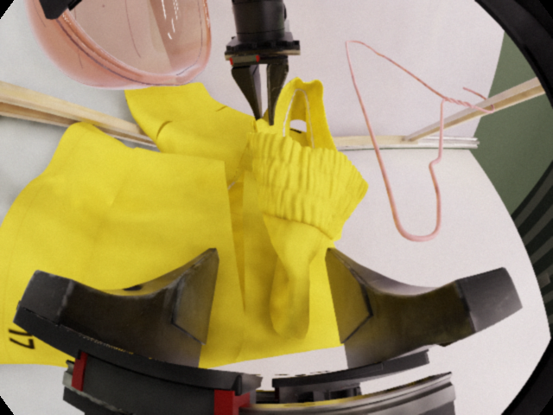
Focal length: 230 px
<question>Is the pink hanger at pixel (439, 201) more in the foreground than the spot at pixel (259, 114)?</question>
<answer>Yes</answer>
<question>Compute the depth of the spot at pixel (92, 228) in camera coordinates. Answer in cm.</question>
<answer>15.0</answer>
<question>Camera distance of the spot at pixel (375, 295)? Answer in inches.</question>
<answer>3.0</answer>
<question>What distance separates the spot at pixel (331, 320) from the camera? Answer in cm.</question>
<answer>15.9</answer>
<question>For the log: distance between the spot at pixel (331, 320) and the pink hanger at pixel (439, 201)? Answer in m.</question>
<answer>0.121</answer>
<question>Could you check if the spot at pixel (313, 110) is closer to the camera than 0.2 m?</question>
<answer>No</answer>
